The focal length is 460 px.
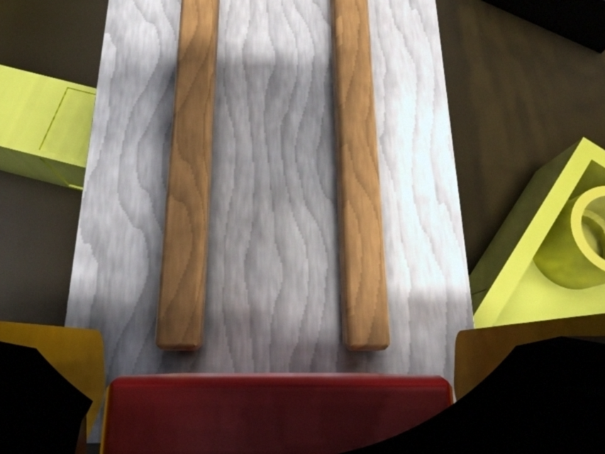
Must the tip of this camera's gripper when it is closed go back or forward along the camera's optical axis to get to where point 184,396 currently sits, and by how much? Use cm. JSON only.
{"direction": "back", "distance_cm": 4.0}

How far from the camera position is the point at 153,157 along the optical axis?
123 millimetres

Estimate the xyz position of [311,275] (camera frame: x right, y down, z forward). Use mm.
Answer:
(2, 12, 117)

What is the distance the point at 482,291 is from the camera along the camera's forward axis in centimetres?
15.8

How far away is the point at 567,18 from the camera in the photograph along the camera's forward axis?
0.698 feet

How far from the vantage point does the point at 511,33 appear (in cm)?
22.1

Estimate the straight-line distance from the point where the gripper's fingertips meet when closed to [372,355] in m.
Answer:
0.028

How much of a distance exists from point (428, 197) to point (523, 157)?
9.9 cm

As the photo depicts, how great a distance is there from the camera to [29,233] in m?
0.174

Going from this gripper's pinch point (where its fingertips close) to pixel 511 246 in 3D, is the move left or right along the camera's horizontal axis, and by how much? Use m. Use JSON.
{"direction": "right", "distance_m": 0.076}

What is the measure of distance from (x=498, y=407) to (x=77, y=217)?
0.187m

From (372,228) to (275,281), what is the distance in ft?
0.090

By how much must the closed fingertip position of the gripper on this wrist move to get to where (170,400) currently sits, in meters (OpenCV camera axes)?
(-0.011, -0.005, -0.040)

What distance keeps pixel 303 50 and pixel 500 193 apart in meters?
0.108

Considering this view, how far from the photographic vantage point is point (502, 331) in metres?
0.075

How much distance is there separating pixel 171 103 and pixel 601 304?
0.170m

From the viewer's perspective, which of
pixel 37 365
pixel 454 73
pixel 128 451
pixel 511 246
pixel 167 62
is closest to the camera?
pixel 37 365

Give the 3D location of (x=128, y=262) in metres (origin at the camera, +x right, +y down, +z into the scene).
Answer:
(-0.044, 0.009, 0.114)

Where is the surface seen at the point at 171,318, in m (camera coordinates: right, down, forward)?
(-0.029, 0.020, 0.102)

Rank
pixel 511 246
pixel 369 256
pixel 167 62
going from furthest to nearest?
pixel 511 246 > pixel 167 62 > pixel 369 256

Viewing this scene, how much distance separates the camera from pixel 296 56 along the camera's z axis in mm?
136

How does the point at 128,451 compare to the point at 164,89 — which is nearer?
the point at 128,451

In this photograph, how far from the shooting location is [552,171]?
0.580 feet

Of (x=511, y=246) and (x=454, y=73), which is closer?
(x=511, y=246)

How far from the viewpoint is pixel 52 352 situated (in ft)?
0.236

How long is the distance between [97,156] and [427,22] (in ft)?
0.344

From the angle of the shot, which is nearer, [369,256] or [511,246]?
[369,256]
